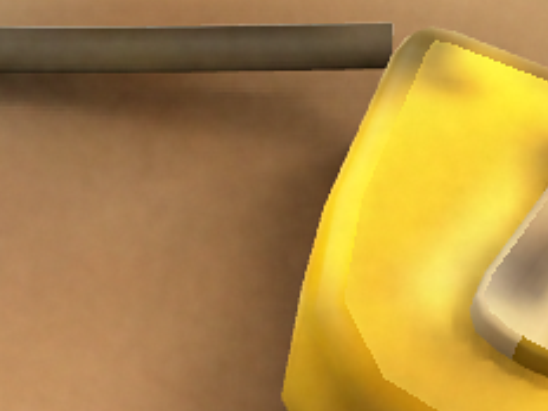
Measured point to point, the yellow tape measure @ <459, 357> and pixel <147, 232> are 5 centimetres apart.
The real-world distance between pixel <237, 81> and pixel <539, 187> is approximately 5 centimetres.
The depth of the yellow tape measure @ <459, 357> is 39 centimetres.
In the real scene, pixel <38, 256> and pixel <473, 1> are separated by 7 centimetres, point to point.
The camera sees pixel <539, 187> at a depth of 41 centimetres.
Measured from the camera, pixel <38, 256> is 42 centimetres away.
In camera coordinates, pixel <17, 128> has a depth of 43 centimetres.
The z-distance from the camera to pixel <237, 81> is 44 centimetres.
